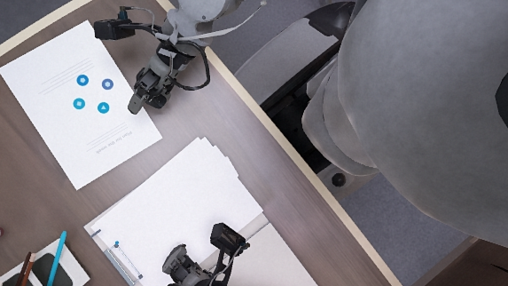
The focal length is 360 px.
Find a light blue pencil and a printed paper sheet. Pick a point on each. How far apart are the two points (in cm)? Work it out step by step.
Light blue pencil: pixel (62, 241), depth ≈ 67.2 cm
Printed paper sheet: pixel (70, 71), depth ≈ 75.8 cm
Offset in the image plane ≈ 34.1 cm
Depth offset = 75.8 - 67.2 = 8.6 cm
Straight-line distance = √(offset in the image plane² + depth offset²) = √(34.1² + 8.6²) = 35.2 cm
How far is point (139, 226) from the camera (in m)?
0.765
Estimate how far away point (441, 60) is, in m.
0.245
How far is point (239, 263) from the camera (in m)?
0.784
